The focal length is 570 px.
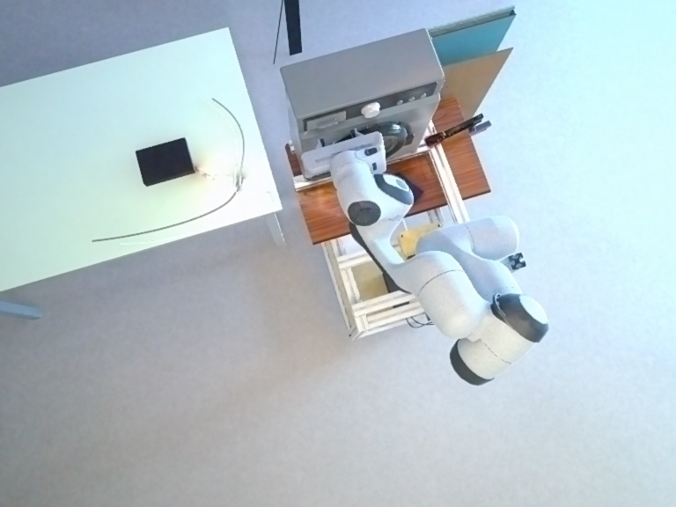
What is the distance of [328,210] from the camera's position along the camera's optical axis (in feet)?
6.006

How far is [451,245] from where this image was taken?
1330 millimetres

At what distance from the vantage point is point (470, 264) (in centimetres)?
129.0

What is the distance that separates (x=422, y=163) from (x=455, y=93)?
31.9 centimetres

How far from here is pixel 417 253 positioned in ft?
4.516

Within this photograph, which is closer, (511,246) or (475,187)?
(511,246)

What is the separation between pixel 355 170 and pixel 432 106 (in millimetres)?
396

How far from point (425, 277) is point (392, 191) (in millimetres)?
227

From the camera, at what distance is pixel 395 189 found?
1.248m

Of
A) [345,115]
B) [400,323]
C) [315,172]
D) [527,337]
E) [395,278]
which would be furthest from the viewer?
[400,323]

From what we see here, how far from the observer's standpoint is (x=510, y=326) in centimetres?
106.2

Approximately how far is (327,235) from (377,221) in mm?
595

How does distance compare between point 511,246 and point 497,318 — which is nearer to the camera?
point 497,318

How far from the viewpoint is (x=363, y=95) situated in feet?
4.546

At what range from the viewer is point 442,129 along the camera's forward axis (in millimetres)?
1893

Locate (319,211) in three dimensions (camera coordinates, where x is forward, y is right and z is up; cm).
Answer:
(183.0, -5.8, 13.5)

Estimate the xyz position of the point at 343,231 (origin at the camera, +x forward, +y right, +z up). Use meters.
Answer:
(1.819, 0.018, 0.072)
